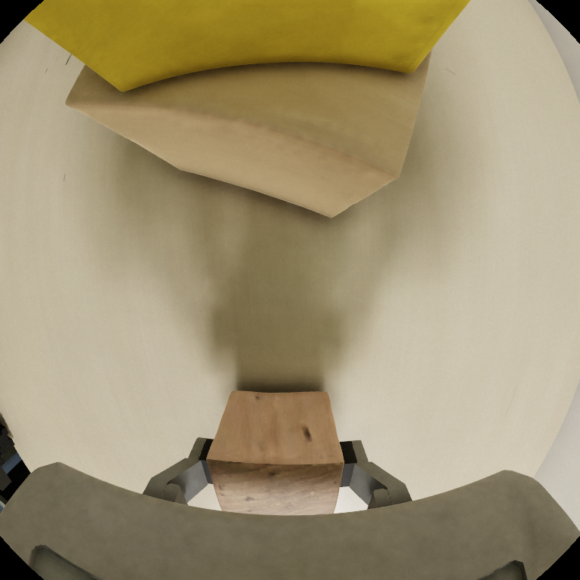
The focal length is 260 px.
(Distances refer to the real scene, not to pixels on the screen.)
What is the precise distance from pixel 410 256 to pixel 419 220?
1.9 cm

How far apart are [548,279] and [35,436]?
49.5cm

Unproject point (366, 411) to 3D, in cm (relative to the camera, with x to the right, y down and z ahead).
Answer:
(4.5, 7.1, 13.7)

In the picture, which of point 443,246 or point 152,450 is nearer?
point 443,246

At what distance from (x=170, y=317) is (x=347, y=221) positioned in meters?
0.102

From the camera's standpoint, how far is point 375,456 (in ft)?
0.474

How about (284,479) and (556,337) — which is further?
(556,337)

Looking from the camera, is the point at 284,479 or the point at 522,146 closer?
the point at 284,479

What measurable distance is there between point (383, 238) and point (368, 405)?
93 mm

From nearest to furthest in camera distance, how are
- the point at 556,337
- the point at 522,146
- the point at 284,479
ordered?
the point at 284,479 → the point at 522,146 → the point at 556,337

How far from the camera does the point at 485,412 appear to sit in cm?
14.0

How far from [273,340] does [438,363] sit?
96mm

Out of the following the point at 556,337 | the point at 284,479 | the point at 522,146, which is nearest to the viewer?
the point at 284,479

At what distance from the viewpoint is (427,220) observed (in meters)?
0.118

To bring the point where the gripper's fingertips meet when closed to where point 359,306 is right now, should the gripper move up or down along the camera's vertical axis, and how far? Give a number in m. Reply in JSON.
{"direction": "up", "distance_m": 0.071}

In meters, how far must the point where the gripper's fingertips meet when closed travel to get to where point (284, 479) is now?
0.035

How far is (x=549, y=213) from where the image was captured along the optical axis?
113mm

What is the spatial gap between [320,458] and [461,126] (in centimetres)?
17.9

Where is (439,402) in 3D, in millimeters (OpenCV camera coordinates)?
(95, 71, 137)

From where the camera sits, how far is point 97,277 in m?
0.125

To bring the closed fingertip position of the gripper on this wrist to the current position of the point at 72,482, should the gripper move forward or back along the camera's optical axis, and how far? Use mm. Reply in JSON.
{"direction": "back", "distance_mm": 59}

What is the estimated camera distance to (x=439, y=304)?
12.6 centimetres

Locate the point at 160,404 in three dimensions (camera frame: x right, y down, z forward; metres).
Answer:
(-0.081, 0.071, 0.139)

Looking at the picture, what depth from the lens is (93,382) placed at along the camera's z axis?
0.138m

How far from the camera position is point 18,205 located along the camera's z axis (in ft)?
0.378

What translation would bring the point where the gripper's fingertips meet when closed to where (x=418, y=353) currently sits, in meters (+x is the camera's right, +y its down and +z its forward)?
(0.076, -0.044, 0.018)

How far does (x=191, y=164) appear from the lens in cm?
9.1
